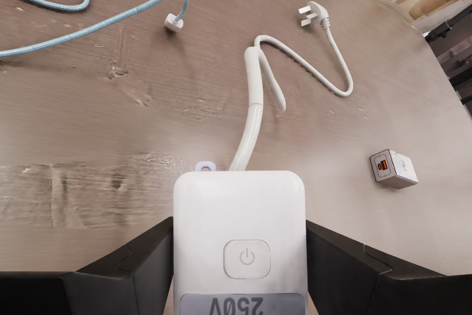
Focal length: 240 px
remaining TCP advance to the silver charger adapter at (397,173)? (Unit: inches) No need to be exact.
8 in
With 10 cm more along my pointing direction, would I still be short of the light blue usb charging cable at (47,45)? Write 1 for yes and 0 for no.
0
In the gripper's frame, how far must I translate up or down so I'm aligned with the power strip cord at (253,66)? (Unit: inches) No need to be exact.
Up by 3 in
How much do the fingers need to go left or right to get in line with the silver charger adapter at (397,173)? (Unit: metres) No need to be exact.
Right by 0.23 m
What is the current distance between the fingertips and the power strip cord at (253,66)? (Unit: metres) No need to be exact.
0.08 m
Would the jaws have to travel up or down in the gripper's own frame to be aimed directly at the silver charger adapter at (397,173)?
Down
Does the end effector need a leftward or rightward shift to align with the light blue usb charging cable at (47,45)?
Left
